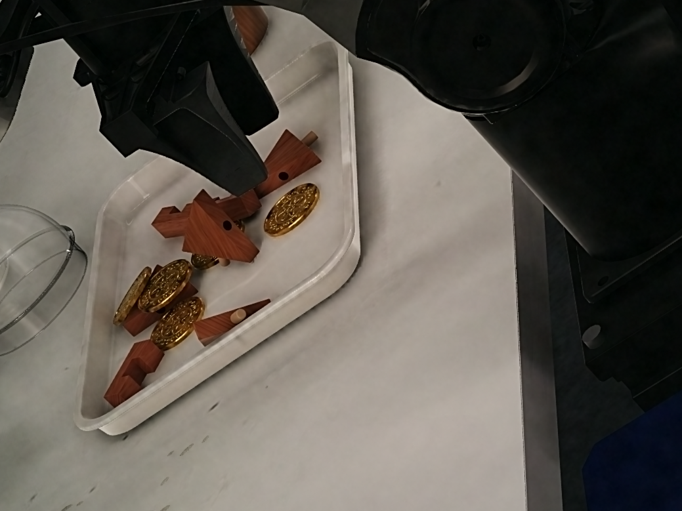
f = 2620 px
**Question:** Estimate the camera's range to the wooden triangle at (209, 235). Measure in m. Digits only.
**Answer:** 1.31

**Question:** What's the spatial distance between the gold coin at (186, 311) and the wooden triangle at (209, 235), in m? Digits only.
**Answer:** 0.04

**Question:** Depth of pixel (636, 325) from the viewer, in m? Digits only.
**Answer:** 1.01

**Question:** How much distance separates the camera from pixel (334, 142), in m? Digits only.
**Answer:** 1.35

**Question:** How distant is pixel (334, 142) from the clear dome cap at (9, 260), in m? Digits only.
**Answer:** 0.20

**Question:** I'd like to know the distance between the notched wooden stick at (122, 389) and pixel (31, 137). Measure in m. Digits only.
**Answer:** 0.42

